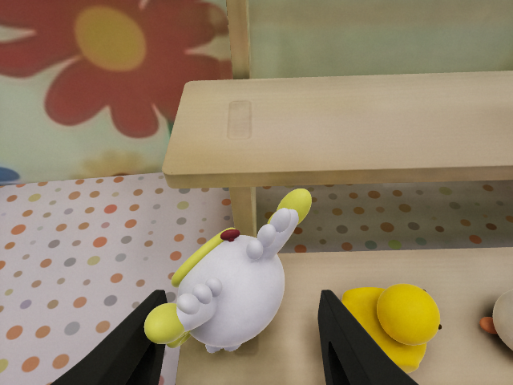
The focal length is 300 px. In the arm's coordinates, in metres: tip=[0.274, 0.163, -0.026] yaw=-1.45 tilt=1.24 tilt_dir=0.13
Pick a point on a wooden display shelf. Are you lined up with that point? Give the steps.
Wooden display shelf: at (372, 139)
Where the gripper would land if lowered vertically: (245, 316)
Error right in the picture ≈ 0.052 m
Error up in the picture ≈ 0.056 m
Picture right, in the arm's axes = (cos(yaw), sin(yaw)) = (cos(-1.45), sin(-1.45)) = (0.121, -0.993)
Picture up, in the arm's axes = (-sin(yaw), cos(yaw)) = (0.993, 0.121)
Move = error right × picture right + error up × picture up = 0.052 × (0.121, -0.993) + 0.056 × (0.993, 0.121) = (0.062, -0.045) m
New position = tip + move = (0.274, 0.163) + (0.062, -0.045) = (0.336, 0.118) m
Distance to move = √(0.062² + (-0.045)²) = 0.077 m
Lined up (within 0.02 m)? 0.077 ≥ 0.02, so no
